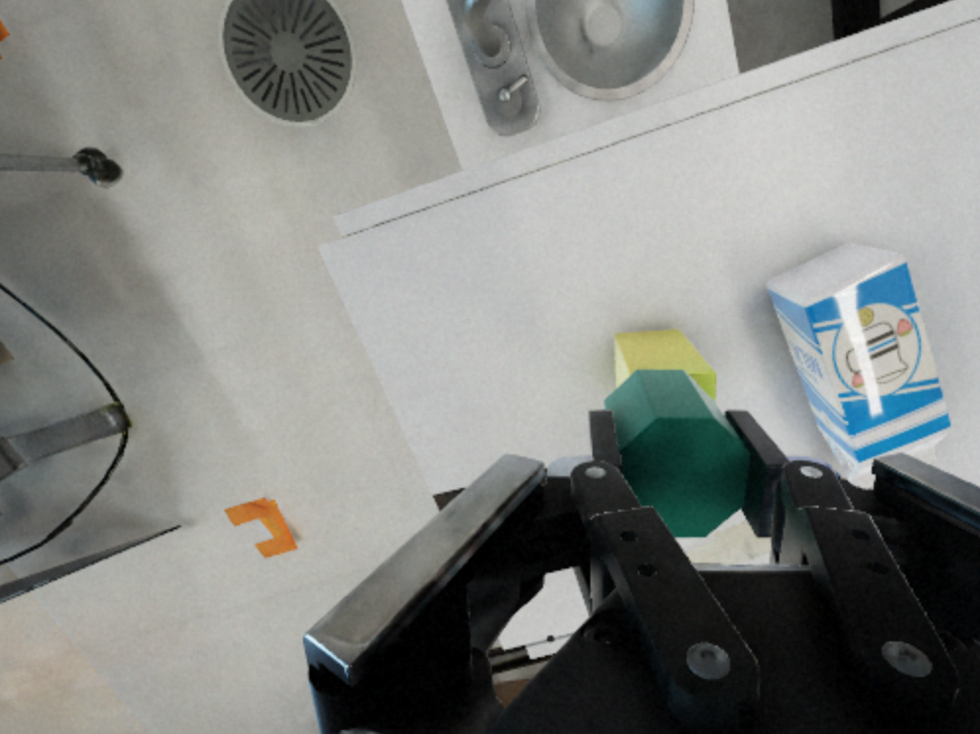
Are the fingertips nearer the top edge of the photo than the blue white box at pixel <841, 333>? no
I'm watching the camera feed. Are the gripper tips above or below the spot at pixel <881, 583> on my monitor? above
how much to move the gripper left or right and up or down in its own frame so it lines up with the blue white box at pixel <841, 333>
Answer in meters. right: 0.071 meters; up: 0.021 meters
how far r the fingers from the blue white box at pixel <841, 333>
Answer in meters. 0.085 meters
